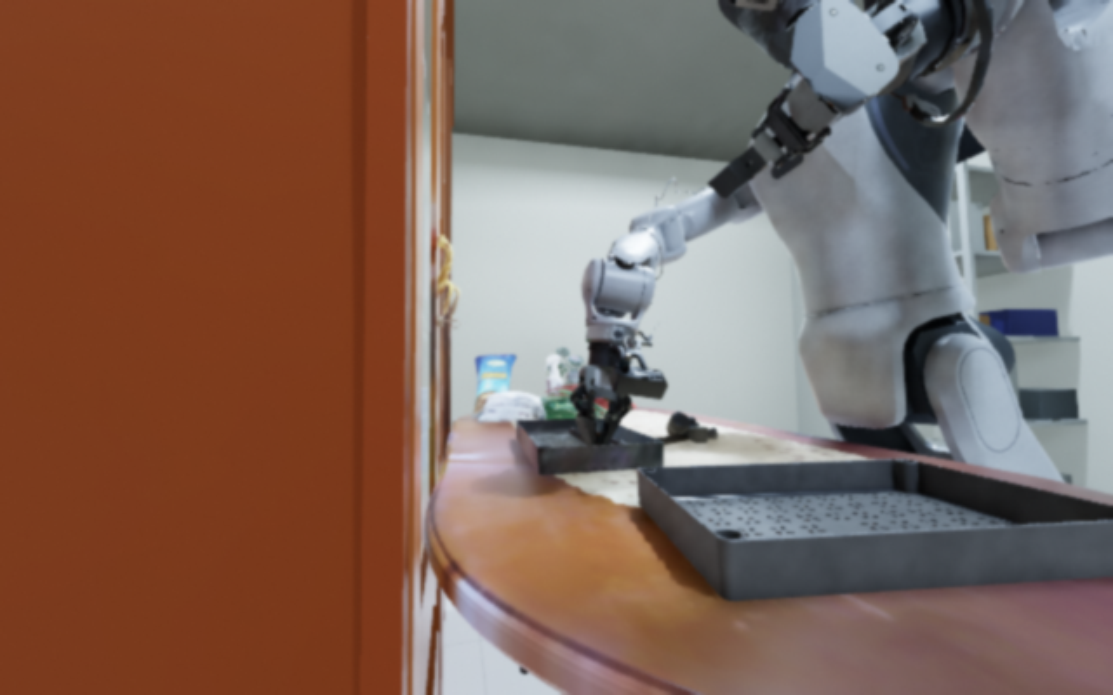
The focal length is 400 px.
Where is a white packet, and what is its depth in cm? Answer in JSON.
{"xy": [501, 405], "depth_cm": 100.4}
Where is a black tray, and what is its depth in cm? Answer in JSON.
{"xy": [1035, 541], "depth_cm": 23.5}
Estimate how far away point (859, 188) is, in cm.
62.0
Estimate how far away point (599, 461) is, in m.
0.501
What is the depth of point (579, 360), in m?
1.320
